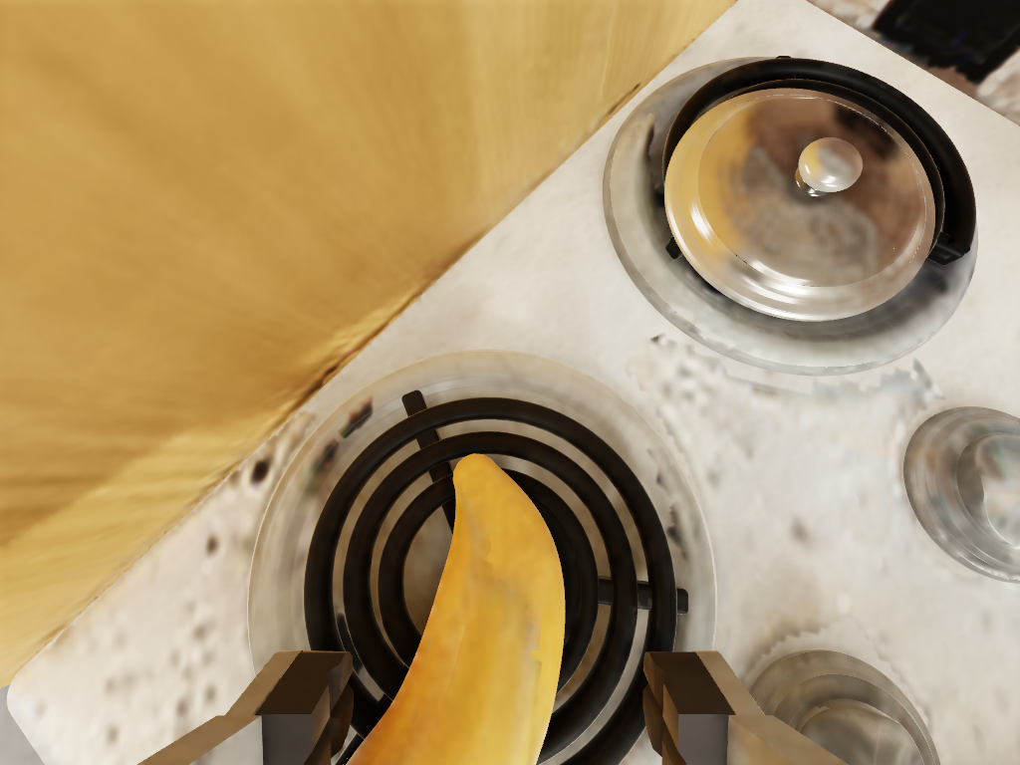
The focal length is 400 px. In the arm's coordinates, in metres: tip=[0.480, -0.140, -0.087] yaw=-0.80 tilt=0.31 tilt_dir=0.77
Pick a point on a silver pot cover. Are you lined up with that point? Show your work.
Silver pot cover: at (778, 214)
Where the gripper would land: (499, 658)
Offset right in the image ≈ 0.081 m
Offset up in the image ≈ 0.118 m
Image right, in the arm's axes = (cos(yaw), sin(yaw)) = (cos(-0.80), sin(-0.80)) = (0.697, -0.717)
Image up, in the arm's axes = (-sin(yaw), cos(yaw)) = (0.717, 0.697)
Move = offset right · image right + offset up · image up = 0.081 · (0.697, -0.717) + 0.118 · (0.717, 0.697) = (0.141, 0.024) m
New position = tip + move = (0.480, -0.140) + (0.141, 0.024) = (0.621, -0.116) m
Length of the move = √(0.141² + 0.024²) = 0.143 m
Lined up (within 0.02 m)? 0.143 ≥ 0.02, so no
